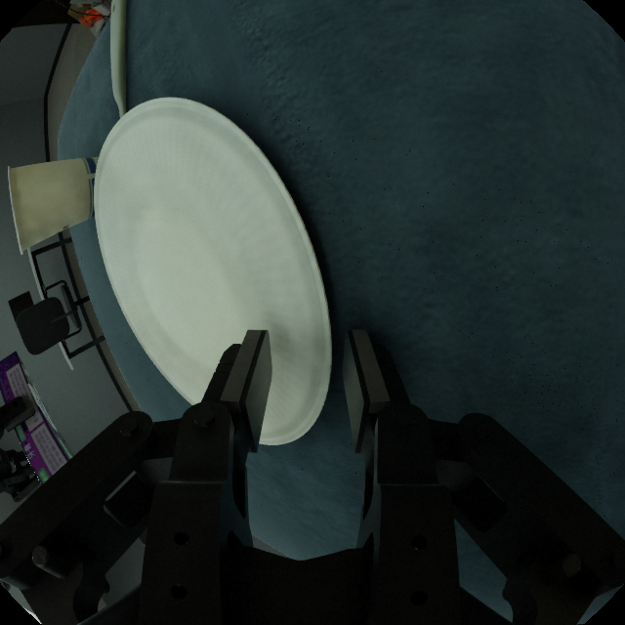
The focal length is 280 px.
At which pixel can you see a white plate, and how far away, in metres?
(191, 179), 0.099 metres

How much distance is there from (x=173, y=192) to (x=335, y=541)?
0.994 feet

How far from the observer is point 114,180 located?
0.127m

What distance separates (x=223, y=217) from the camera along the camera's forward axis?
10.1 centimetres

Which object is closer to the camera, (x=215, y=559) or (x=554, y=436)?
(x=215, y=559)

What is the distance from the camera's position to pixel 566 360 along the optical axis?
0.205 ft

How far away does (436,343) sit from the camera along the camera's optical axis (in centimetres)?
8.7

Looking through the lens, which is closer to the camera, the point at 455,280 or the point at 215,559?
the point at 215,559

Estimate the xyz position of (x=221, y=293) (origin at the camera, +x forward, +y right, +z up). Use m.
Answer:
(0.129, -0.043, 0.009)

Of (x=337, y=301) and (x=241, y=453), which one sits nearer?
(x=241, y=453)

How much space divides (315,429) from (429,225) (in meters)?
0.114

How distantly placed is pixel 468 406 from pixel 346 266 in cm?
6.7

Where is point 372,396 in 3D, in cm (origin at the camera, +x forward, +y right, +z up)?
(6.7, 1.5, -2.1)

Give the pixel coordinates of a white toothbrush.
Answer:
(115, 62)

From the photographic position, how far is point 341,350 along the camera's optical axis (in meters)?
0.110

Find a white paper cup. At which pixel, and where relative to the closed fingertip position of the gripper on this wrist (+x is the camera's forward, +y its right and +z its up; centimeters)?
(37, 208), offset (2.6, -19.1, 9.0)

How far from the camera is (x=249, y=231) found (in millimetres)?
96

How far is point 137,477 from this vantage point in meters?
0.059

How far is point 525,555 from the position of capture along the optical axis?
0.113ft

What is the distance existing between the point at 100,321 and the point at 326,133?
42.3 centimetres
